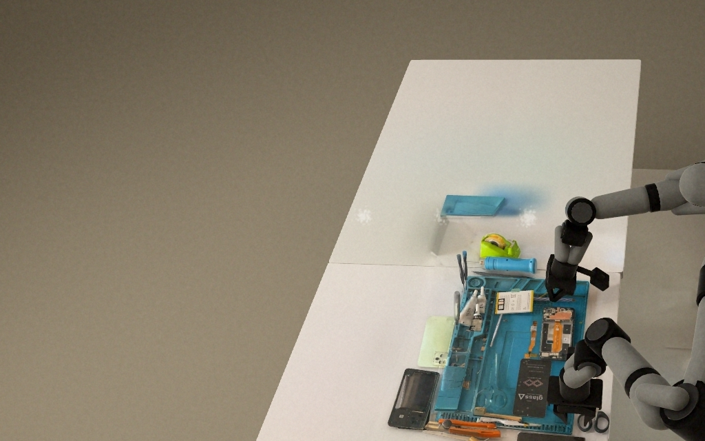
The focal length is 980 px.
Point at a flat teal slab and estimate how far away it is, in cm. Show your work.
Position in the image: (456, 205)
Opposite edges: (443, 206), (500, 206)
Size in pixels = 500 - 443 = 57 px
Real size ~ 15.7 cm
Distance = focal length * real size / size in pixels = 980 * 15.7 / 57 = 269.9 cm
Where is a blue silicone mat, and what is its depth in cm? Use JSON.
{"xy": [477, 381], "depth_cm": 222.6}
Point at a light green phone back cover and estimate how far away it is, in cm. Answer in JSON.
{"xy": [440, 350], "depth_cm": 232.1}
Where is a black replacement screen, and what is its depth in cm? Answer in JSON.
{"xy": [529, 392], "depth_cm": 217.9}
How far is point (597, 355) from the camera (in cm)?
176.3
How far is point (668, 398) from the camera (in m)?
1.48
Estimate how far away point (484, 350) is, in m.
2.29
